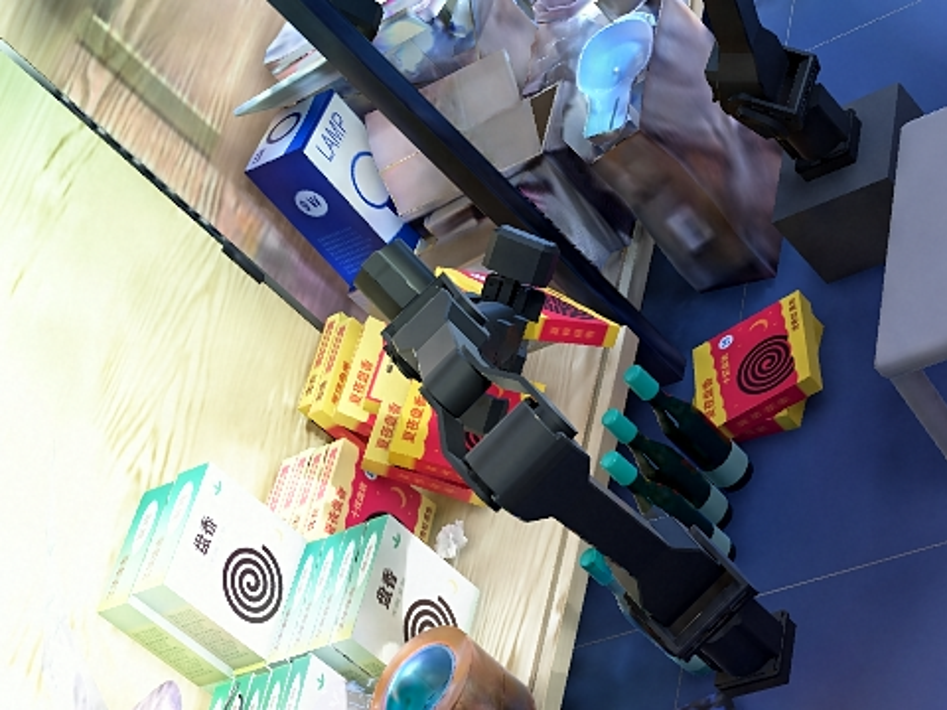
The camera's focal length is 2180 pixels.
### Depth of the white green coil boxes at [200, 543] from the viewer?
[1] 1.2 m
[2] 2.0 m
[2] 2.0 m

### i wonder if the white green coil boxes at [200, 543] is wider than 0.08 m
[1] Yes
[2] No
[1] Yes

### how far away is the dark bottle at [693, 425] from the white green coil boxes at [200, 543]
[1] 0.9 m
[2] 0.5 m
[2] 0.5 m

